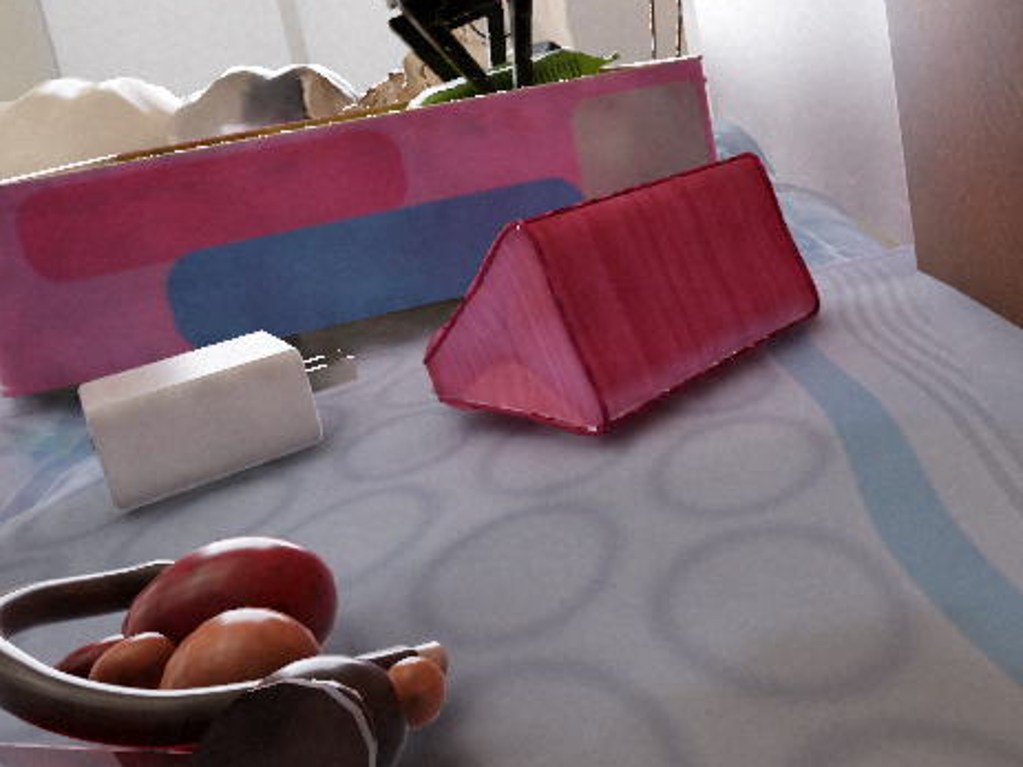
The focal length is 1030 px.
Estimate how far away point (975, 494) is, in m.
0.171
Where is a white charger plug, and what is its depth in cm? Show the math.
Location: (224, 425)
Edge pixels: (95, 451), (353, 361)
Apparent size = √((353 − 95)² + (451 − 361)²) = 273 px
Actual size ≈ 6.7 cm
Distance = focal length × actual size / apparent size = 1030 × 6.7 / 273 = 25.3 cm
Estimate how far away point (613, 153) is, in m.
0.391
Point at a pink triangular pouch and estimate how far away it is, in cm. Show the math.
Location: (714, 268)
Edge pixels: (431, 381), (788, 228)
Apparent size = √((788 − 431)² + (381 − 228)²) = 388 px
Actual size ≈ 10.8 cm
Distance = focal length × actual size / apparent size = 1030 × 10.8 / 388 = 28.7 cm
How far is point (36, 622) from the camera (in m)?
0.142
